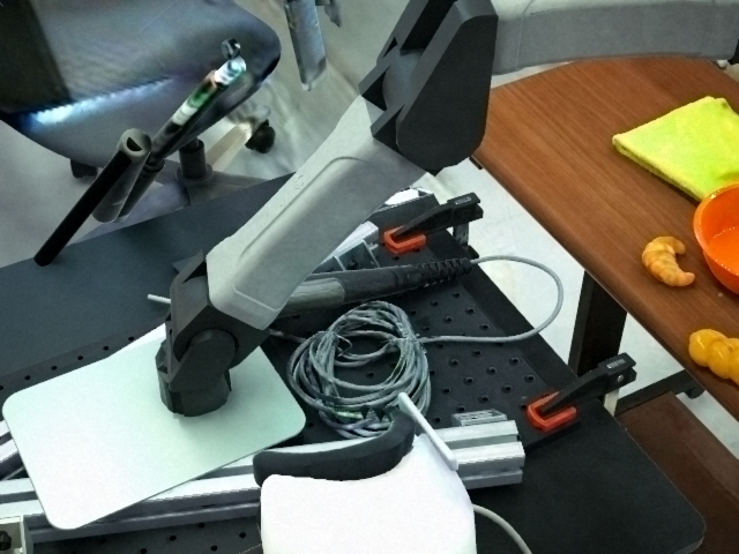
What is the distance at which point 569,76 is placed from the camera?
1.40 meters

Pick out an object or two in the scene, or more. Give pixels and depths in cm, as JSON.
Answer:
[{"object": "coiled grey cable", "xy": [357, 319], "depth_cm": 108.8}, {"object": "lumpy toy", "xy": [713, 356], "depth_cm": 103.7}]

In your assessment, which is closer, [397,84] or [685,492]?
[397,84]

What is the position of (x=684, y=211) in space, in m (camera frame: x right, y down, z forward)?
(0.329, -0.068, 1.213)

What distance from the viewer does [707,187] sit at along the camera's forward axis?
47.67 inches

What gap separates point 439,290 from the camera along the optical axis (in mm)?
1158

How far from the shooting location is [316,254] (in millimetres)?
890

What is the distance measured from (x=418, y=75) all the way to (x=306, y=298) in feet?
1.07

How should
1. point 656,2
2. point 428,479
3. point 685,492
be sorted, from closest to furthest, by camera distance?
point 656,2, point 428,479, point 685,492

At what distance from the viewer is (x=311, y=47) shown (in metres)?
1.92

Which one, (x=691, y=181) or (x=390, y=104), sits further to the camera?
(x=691, y=181)

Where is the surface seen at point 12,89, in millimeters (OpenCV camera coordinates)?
(-555, -292, 1801)

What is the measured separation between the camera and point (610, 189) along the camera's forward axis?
4.069ft

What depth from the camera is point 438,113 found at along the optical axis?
2.599 feet

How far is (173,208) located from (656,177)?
1.19m

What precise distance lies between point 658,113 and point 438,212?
32.5 cm

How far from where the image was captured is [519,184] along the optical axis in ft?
4.10

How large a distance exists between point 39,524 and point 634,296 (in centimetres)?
58.4
